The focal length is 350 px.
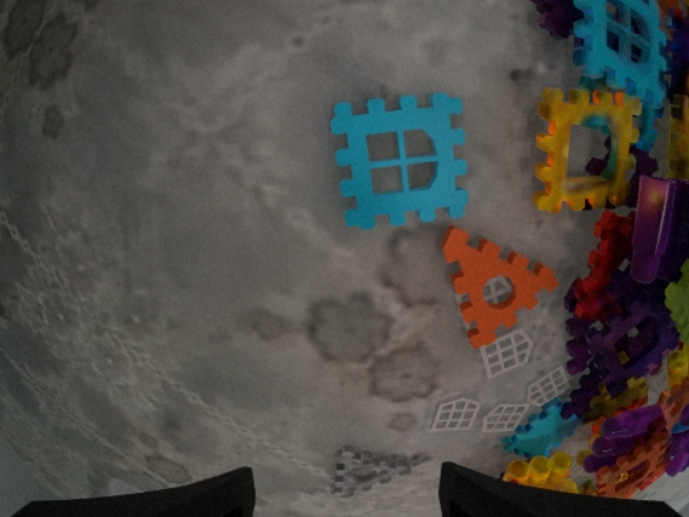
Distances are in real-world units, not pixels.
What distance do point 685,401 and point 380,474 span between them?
210 millimetres

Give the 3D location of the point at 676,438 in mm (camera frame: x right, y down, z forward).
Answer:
(310, 171, 196)

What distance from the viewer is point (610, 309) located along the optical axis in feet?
0.435

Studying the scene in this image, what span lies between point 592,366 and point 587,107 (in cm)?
13.0

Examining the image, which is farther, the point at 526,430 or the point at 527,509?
the point at 526,430

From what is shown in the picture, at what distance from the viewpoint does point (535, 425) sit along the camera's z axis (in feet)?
0.579

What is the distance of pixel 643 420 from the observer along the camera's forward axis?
0.130 meters

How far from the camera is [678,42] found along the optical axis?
8.6 cm

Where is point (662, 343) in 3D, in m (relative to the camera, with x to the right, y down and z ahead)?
(0.153, 0.041, 0.118)

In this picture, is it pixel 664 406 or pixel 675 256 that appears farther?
pixel 664 406

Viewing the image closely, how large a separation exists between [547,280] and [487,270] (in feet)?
0.101

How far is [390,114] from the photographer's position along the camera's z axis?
0.371ft

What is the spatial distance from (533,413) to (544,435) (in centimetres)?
2.4

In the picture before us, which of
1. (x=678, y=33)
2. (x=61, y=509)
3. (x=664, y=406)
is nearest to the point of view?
(x=61, y=509)

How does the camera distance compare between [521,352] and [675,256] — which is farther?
[521,352]

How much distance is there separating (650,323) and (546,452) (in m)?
0.122

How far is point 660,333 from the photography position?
0.117 metres

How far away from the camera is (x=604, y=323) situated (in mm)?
136

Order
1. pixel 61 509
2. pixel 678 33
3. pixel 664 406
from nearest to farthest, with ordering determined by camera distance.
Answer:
pixel 61 509
pixel 678 33
pixel 664 406

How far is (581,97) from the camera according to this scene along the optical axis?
0.314 feet

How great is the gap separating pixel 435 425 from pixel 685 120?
0.198 m

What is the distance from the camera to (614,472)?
12.9cm

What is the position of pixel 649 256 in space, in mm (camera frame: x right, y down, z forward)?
(115, -1, 99)
